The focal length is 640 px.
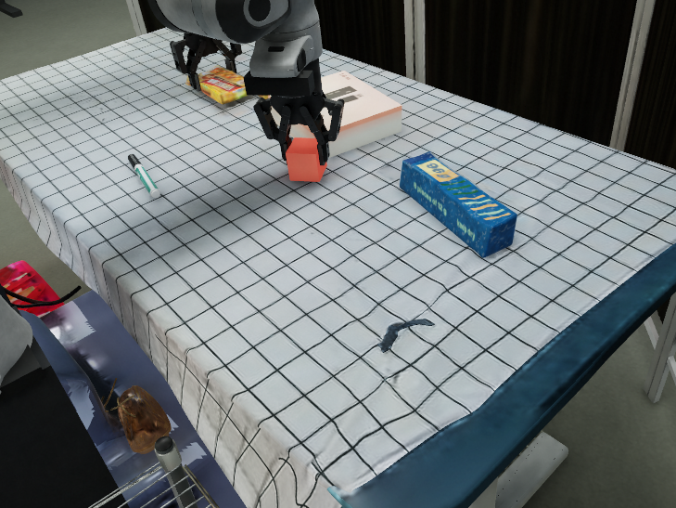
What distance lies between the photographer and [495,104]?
1654 mm

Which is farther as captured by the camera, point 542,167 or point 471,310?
point 542,167

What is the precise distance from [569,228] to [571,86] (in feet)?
2.933

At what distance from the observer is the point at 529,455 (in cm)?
136.7

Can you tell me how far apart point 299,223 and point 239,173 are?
187 mm

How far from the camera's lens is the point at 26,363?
71.9cm

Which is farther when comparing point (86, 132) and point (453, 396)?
point (86, 132)

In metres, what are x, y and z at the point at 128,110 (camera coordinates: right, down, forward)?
(-0.417, -0.286, 1.275)

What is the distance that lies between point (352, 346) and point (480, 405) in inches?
6.17

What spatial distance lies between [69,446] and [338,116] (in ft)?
1.869

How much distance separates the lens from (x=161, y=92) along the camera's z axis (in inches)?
52.35

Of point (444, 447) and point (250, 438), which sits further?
point (250, 438)

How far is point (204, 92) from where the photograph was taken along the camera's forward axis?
50.33 inches

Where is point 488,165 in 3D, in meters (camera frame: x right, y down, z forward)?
(0.234, -0.137, 0.985)

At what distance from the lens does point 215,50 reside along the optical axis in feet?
4.163

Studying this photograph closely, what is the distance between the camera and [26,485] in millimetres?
792

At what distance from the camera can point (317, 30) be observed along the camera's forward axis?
0.863m
